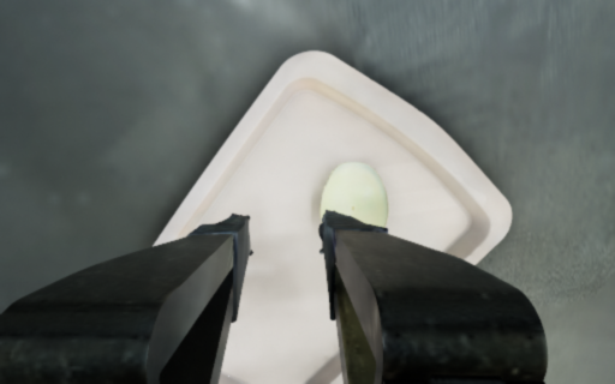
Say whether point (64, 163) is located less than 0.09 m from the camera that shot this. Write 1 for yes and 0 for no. 0
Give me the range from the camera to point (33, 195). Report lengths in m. Its depth is about 0.203 m.
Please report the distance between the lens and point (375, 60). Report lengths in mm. The depth is 175 mm.
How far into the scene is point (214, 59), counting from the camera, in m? I'd estimate 0.175 m.
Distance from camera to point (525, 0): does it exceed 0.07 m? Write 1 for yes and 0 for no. 1
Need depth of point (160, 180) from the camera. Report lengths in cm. I'd say 20.0 cm.
